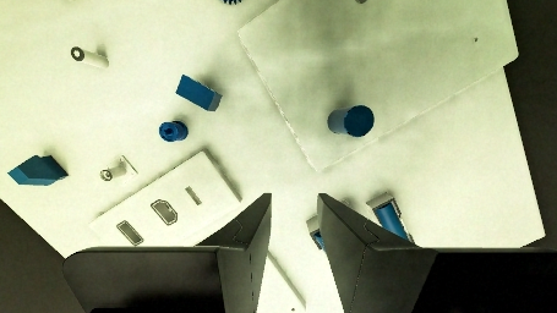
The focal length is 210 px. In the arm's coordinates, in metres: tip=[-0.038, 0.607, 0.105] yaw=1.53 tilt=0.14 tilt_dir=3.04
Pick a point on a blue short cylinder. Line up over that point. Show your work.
Blue short cylinder: at (344, 121)
Where the gripper would land: (288, 174)
Gap right in the image ≈ 0.026 m
Gap up in the image ≈ 0.043 m
Image right, in the arm's axes = (cos(yaw), sin(yaw)) = (cos(1.53), sin(1.53)) = (0.041, 0.999)
Image up, in the arm's axes = (-sin(yaw), cos(yaw)) = (-0.999, 0.041)
Move = gap right * image right + gap up * image up = 0.026 * (0.041, 0.999) + 0.043 * (-0.999, 0.041) = (-0.042, 0.028) m
Goal = tip + move = (-0.038, 0.607) + (-0.042, 0.028) = (-0.080, 0.635) m
Distance to move = sqrt((-0.042)^2 + 0.028^2) = 0.050 m
Already lined up (within 0.02 m)? 0.050 >= 0.02, so no
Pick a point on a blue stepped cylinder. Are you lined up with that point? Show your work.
Blue stepped cylinder: at (171, 135)
Where the gripper would land: (288, 174)
Gap right in the image ≈ -0.082 m
Gap up in the image ≈ 0.033 m
Image right, in the arm's axes = (cos(yaw), sin(yaw)) = (cos(1.53), sin(1.53)) = (0.041, 0.999)
Image up, in the arm's axes = (-sin(yaw), cos(yaw)) = (-0.999, 0.041)
Move = gap right * image right + gap up * image up = -0.082 * (0.041, 0.999) + 0.033 * (-0.999, 0.041) = (-0.036, -0.081) m
Goal = tip + move = (-0.038, 0.607) + (-0.036, -0.081) = (-0.074, 0.526) m
Distance to move = sqrt((-0.036)^2 + (-0.081)^2) = 0.089 m
Lined up (within 0.02 m)? 0.089 >= 0.02, so no
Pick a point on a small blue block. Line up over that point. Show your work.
Small blue block: at (37, 166)
Where the gripper would land: (288, 174)
Gap right in the image ≈ -0.179 m
Gap up in the image ≈ 0.010 m
Image right, in the arm's axes = (cos(yaw), sin(yaw)) = (cos(1.53), sin(1.53)) = (0.041, 0.999)
Image up, in the arm's axes = (-sin(yaw), cos(yaw)) = (-0.999, 0.041)
Move = gap right * image right + gap up * image up = -0.179 * (0.041, 0.999) + 0.010 * (-0.999, 0.041) = (-0.017, -0.178) m
Goal = tip + move = (-0.038, 0.607) + (-0.017, -0.178) = (-0.055, 0.429) m
Distance to move = sqrt((-0.017)^2 + (-0.178)^2) = 0.179 m
Already lined up (within 0.02 m)? 0.179 >= 0.02, so no
